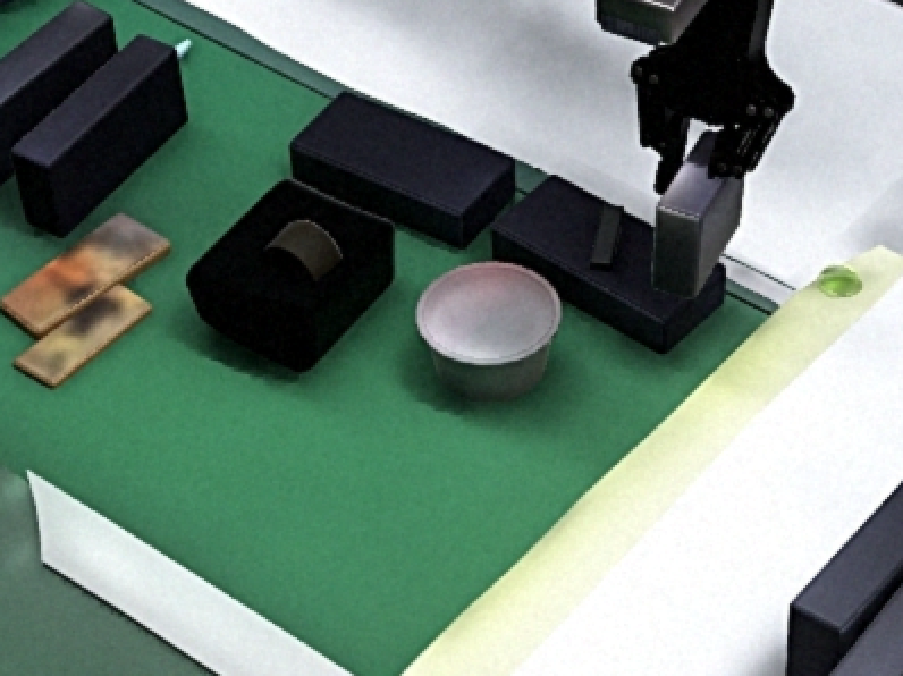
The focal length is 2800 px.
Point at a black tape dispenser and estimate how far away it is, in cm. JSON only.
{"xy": [273, 268], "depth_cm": 169.3}
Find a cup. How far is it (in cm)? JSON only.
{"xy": [500, 330], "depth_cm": 165.8}
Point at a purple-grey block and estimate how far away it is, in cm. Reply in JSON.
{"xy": [693, 255], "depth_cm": 159.0}
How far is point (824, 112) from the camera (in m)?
1.805
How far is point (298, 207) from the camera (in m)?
1.731
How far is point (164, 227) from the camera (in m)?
1.804
